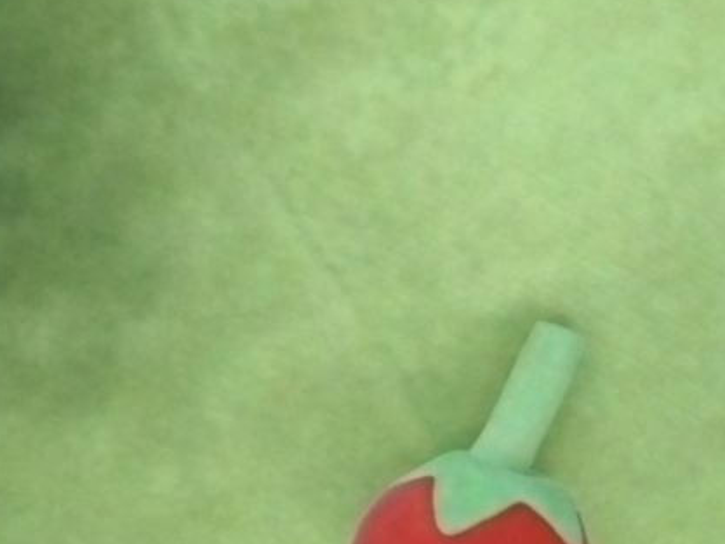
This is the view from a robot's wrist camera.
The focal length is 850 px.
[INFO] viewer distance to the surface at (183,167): 181 mm
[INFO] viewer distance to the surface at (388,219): 179 mm
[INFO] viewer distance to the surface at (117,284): 192 mm
